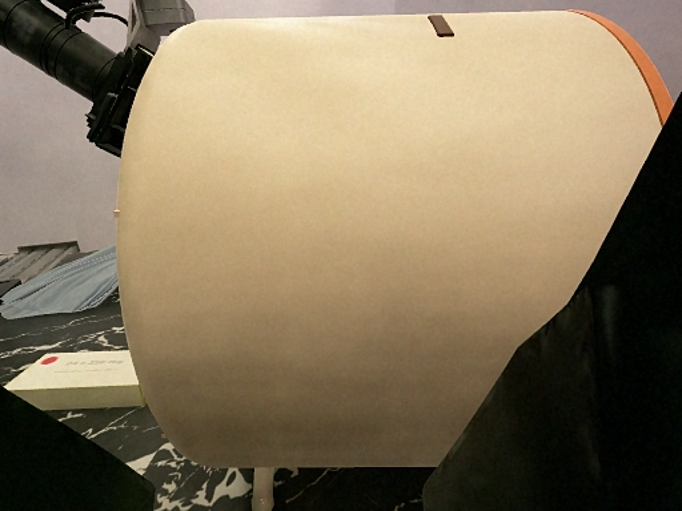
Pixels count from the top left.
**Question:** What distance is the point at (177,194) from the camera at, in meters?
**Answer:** around 0.10 meters

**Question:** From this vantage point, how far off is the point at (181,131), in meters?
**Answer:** around 0.11 meters

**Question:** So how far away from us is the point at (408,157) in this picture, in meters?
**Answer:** around 0.10 meters

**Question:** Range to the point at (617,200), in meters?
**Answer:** around 0.10 meters

